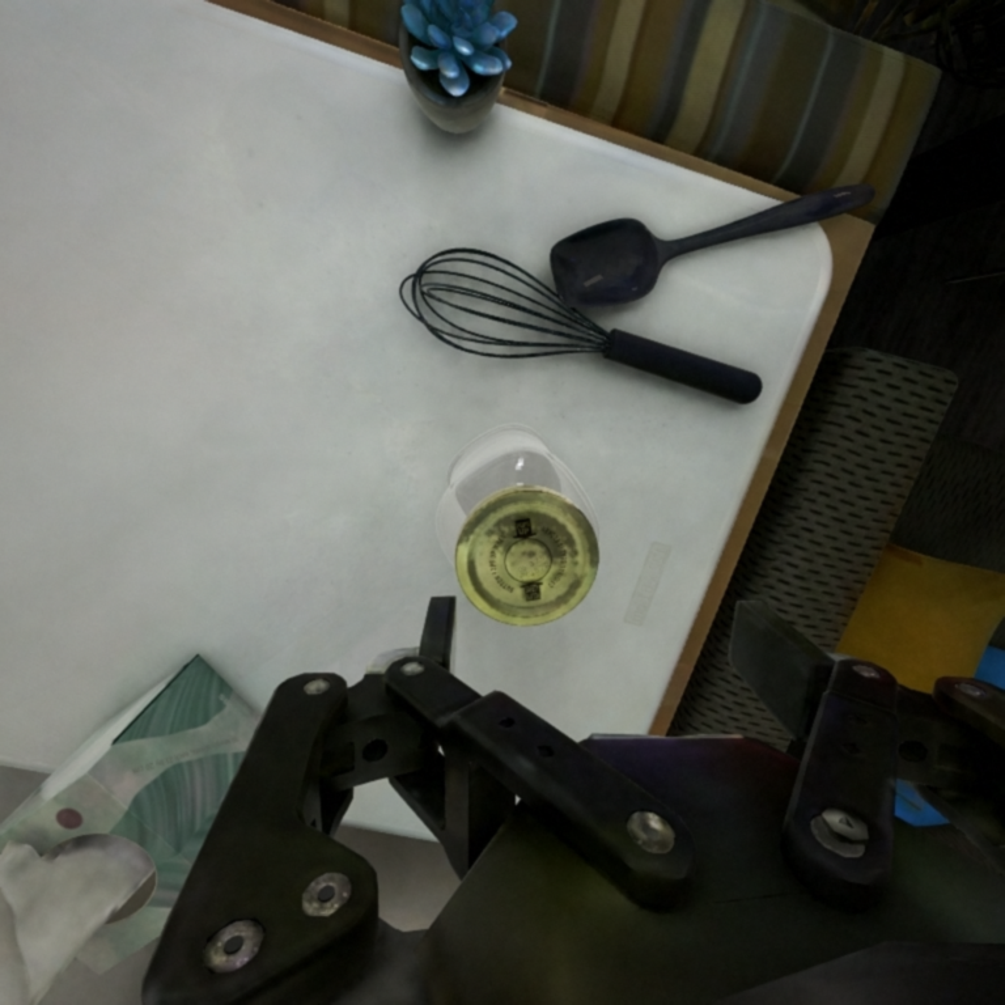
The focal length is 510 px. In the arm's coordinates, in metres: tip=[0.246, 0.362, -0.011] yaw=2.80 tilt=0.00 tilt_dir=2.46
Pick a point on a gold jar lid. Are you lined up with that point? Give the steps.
Gold jar lid: pixel (501, 572)
Spot straight below the gripper: (556, 543)
Error right in the picture ≈ -0.025 m
Error up in the picture ≈ -0.014 m
Picture right, in the arm's axes = (cos(yaw), sin(yaw)) = (cos(2.80), sin(2.80)) = (-0.942, 0.335)
Picture up, in the arm's axes = (-sin(yaw), cos(yaw)) = (-0.335, -0.942)
Move = error right * picture right + error up * picture up = -0.025 * (-0.942, 0.335) + (-0.014) * (-0.335, -0.942) = (0.028, 0.005) m
Goal = tip + move = (0.246, 0.362) + (0.028, 0.005) = (0.274, 0.367) m
Length of the move = sqrt(0.028^2 + 0.005^2) = 0.028 m
Lined up (within 0.02 m)? 0.028 >= 0.02, so no
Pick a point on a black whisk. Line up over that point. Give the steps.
Black whisk: pixel (624, 350)
Spot straight below the gripper: (556, 543)
Error right in the picture ≈ 0.063 m
Error up in the picture ≈ 0.090 m
Picture right, in the arm's axes = (cos(yaw), sin(yaw)) = (cos(2.80), sin(2.80)) = (-0.942, 0.335)
Picture up, in the arm's axes = (-sin(yaw), cos(yaw)) = (-0.335, -0.942)
Move = error right * picture right + error up * picture up = 0.063 * (-0.942, 0.335) + 0.090 * (-0.335, -0.942) = (-0.089, -0.064) m
Goal = tip + move = (0.246, 0.362) + (-0.089, -0.064) = (0.157, 0.298) m
Length of the move = sqrt((-0.089)^2 + (-0.064)^2) = 0.110 m
Already lined up (within 0.02 m)? 0.110 >= 0.02, so no
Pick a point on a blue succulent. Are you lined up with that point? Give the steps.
Blue succulent: pixel (469, 70)
Spot straight below the gripper: (556, 543)
Error right in the picture ≈ -0.045 m
Error up in the picture ≈ 0.238 m
Picture right, in the arm's axes = (cos(yaw), sin(yaw)) = (cos(2.80), sin(2.80)) = (-0.942, 0.335)
Picture up, in the arm's axes = (-sin(yaw), cos(yaw)) = (-0.335, -0.942)
Move = error right * picture right + error up * picture up = -0.045 * (-0.942, 0.335) + 0.238 * (-0.335, -0.942) = (-0.037, -0.239) m
Goal = tip + move = (0.246, 0.362) + (-0.037, -0.239) = (0.209, 0.123) m
Length of the move = sqrt((-0.037)^2 + (-0.239)^2) = 0.242 m
Lined up (within 0.02 m)? 0.242 >= 0.02, so no
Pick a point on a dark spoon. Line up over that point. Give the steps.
Dark spoon: pixel (585, 257)
Spot straight below the gripper: (556, 543)
Error right in the picture ≈ 0.035 m
Error up in the picture ≈ 0.152 m
Picture right, in the arm's axes = (cos(yaw), sin(yaw)) = (cos(2.80), sin(2.80)) = (-0.942, 0.335)
Picture up, in the arm's axes = (-sin(yaw), cos(yaw)) = (-0.335, -0.942)
Move = error right * picture right + error up * picture up = 0.035 * (-0.942, 0.335) + 0.152 * (-0.335, -0.942) = (-0.084, -0.131) m
Goal = tip + move = (0.246, 0.362) + (-0.084, -0.131) = (0.162, 0.231) m
Length of the move = sqrt((-0.084)^2 + (-0.131)^2) = 0.156 m
Already lined up (within 0.02 m)? 0.156 >= 0.02, so no
